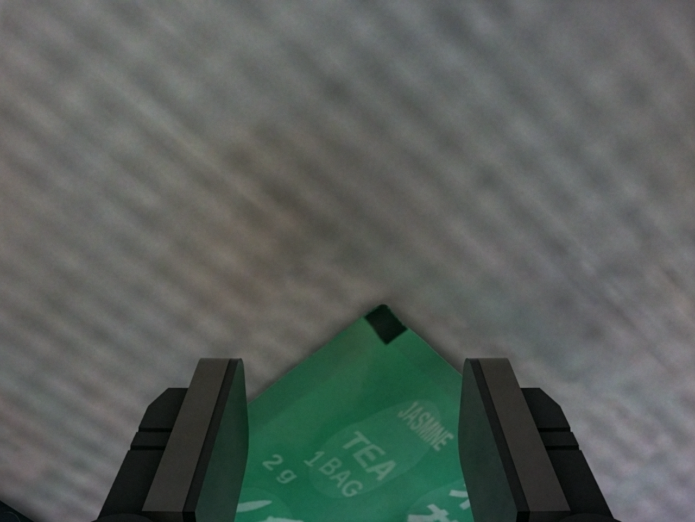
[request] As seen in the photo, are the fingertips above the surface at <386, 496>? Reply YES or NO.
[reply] YES.
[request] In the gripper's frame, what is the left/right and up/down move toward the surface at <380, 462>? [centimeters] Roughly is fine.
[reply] The gripper should go 1 centimeter right and 4 centimeters down.
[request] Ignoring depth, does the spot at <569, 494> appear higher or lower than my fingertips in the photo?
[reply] In the photo, the spot at <569, 494> appears lower than the fingertips.
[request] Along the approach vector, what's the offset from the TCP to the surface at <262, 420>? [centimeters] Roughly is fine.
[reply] The surface at <262, 420>: 4 centimeters.
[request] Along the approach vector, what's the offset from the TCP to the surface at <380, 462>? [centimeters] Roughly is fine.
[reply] The surface at <380, 462>: 4 centimeters.
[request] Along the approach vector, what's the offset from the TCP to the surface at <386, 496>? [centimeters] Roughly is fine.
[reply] The surface at <386, 496>: 4 centimeters.
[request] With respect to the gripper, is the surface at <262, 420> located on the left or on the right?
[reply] left
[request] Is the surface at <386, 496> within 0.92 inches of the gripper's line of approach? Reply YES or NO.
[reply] NO
